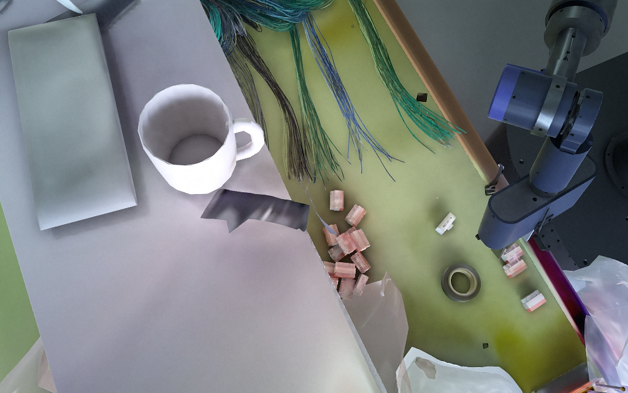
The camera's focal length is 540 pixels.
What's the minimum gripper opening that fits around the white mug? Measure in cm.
9.2 centimetres
